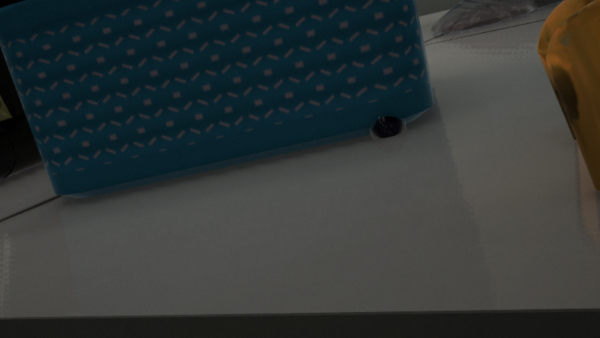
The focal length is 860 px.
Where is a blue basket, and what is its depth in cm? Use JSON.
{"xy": [141, 41], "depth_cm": 27.1}
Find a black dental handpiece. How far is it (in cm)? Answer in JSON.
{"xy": [20, 150], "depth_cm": 42.1}
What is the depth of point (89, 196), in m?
0.291
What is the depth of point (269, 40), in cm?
26.3
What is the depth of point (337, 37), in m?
0.259
